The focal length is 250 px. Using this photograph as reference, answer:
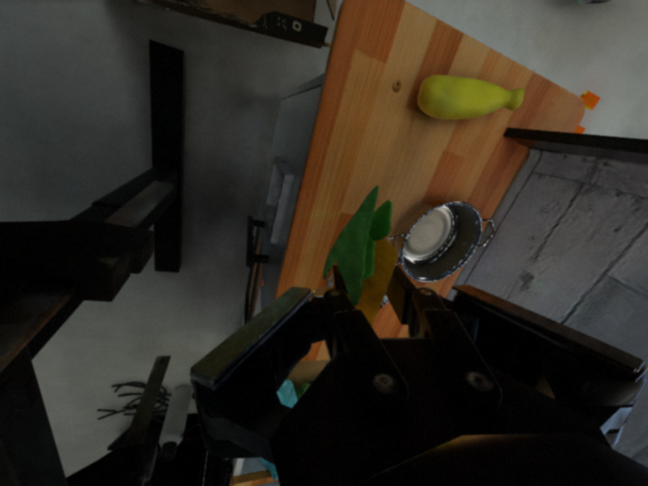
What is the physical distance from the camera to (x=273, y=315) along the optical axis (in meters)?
0.10

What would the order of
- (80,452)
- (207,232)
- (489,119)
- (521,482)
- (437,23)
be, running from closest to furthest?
(521,482)
(437,23)
(489,119)
(207,232)
(80,452)

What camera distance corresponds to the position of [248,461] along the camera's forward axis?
19.37 inches

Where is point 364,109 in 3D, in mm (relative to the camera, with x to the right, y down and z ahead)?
(36, -117, 217)

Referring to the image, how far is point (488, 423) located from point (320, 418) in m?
0.04

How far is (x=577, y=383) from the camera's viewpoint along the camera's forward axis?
0.07 m

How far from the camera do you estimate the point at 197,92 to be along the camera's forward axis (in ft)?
2.09

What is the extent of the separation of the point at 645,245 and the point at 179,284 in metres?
1.02

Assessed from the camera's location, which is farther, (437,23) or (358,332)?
(437,23)

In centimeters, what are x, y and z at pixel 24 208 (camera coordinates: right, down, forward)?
(-79.0, -9.0, 65.7)

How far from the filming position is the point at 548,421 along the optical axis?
0.205ft

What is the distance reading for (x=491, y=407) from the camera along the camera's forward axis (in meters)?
0.06

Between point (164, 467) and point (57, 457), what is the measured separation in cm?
137.7

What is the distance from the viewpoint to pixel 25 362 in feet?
0.40

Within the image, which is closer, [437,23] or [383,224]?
[383,224]

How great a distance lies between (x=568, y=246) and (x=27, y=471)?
0.43 m

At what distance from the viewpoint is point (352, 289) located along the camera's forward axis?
3.90 inches
